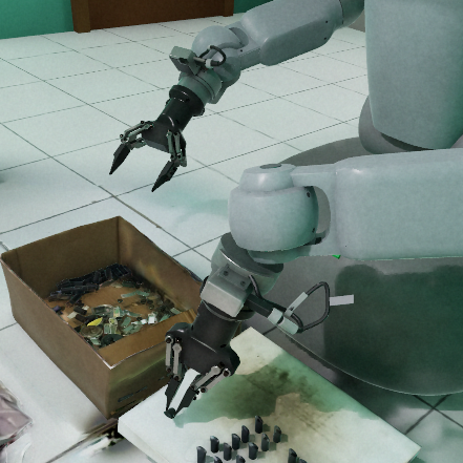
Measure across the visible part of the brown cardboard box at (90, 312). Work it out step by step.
True size ≈ 28.9 cm
Endpoints: (46, 355), (159, 247)
Size in the image = √((159 - 46)² + (355 - 247)²) = 156 px
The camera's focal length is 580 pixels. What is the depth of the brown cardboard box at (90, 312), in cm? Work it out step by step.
Depth = focal length · true size / size in the image = 580 · 28.9 / 156 = 107.4 cm
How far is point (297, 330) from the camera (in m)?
0.585
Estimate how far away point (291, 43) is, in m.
1.070
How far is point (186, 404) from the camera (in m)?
0.713
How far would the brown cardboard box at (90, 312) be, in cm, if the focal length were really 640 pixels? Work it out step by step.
Depth = focal length · true size / size in the image = 640 · 28.9 / 156 = 118.6 cm
